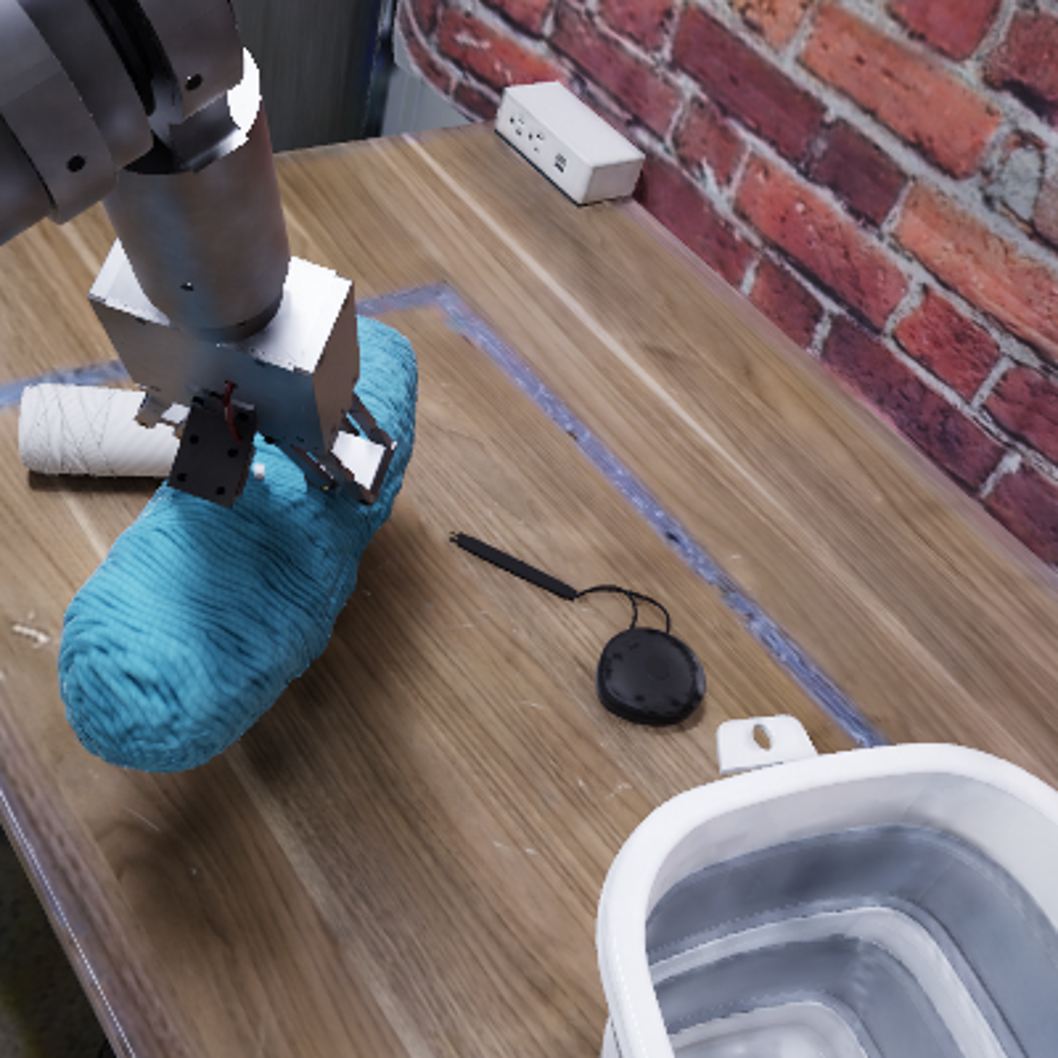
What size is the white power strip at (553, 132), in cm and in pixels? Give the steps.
Actual size ~ 15.6 cm
Opposite edges: (504, 90), (627, 195)
Apparent size = sqrt((627 - 504)**2 + (195 - 90)**2) = 162 px
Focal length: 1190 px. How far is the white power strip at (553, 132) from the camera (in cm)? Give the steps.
Distance = focal length * actual size / apparent size = 1190 * 15.6 / 162 = 114.6 cm
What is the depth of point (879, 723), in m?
0.782
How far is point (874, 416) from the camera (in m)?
1.011
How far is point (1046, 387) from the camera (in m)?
0.895
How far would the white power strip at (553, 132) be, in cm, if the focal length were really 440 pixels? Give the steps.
Distance = focal length * actual size / apparent size = 440 * 15.6 / 162 = 42.4 cm
